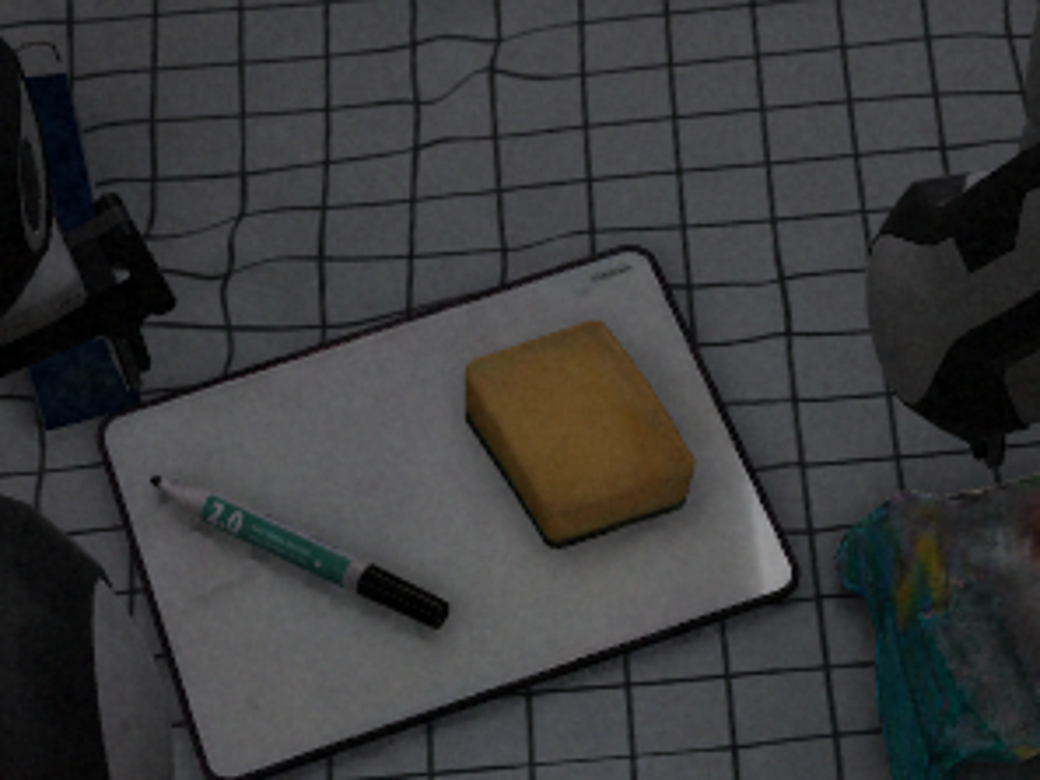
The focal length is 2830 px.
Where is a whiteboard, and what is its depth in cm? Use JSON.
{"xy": [239, 634], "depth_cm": 137.9}
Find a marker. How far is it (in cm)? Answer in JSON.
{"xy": [239, 519], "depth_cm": 139.3}
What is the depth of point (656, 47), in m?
1.563
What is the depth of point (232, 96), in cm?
155.8
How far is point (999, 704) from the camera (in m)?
1.310
